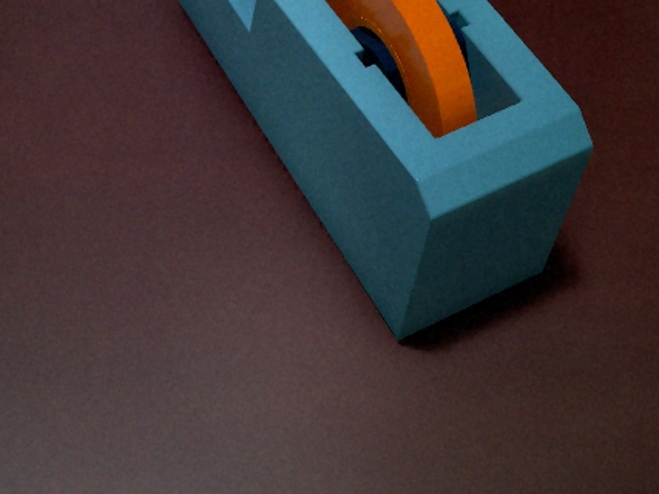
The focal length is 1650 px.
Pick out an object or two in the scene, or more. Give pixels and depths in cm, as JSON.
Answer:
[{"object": "blue tape dispenser", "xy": [502, 169], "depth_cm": 35.0}]

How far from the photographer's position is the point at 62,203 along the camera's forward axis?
40.4 cm

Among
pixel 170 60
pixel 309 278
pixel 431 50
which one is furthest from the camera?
pixel 170 60

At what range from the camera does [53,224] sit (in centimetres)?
40.0

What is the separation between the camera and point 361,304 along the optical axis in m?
0.398

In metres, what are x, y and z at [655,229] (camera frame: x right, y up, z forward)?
(0.082, 0.004, 0.417)

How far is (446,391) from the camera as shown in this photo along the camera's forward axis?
1.276ft

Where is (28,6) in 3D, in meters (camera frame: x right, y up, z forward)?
(-0.079, 0.063, 0.432)

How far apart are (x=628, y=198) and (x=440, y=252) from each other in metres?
0.080

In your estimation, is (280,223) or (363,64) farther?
(280,223)

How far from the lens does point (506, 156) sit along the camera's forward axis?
35.1 cm

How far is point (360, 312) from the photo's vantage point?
397 mm

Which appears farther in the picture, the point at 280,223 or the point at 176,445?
the point at 280,223

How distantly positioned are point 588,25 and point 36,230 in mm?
159

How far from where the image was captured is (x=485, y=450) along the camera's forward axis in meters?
0.383

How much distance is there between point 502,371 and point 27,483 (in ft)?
0.374

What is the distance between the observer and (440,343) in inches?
15.55

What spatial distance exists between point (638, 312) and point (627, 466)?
0.041 metres
